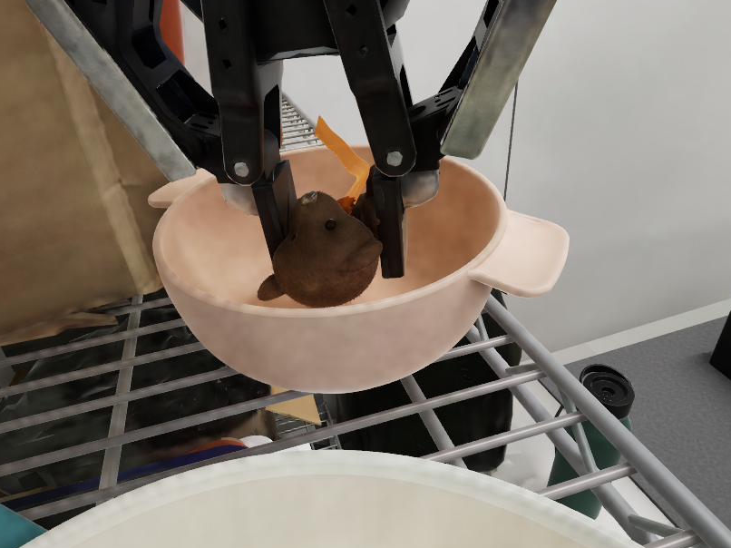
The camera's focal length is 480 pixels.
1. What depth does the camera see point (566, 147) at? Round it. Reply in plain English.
Roughly 37 inches from the viewpoint.
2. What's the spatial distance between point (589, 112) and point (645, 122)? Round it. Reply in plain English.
Estimated: 6 inches.
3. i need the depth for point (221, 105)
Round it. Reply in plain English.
It's 5 inches away.
